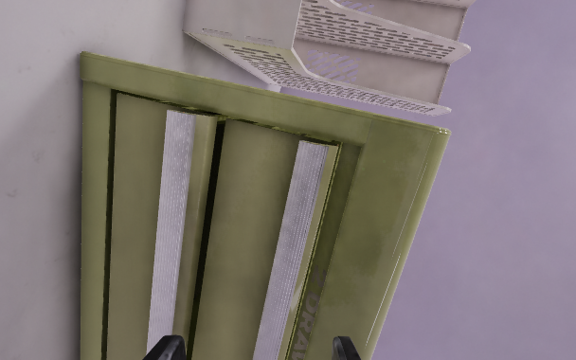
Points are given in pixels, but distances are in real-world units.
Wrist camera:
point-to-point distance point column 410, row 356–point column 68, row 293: 18.0 in.
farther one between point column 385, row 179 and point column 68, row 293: Point column 68, row 293.
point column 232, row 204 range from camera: 6.0 in.
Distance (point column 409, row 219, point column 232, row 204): 3.6 in.
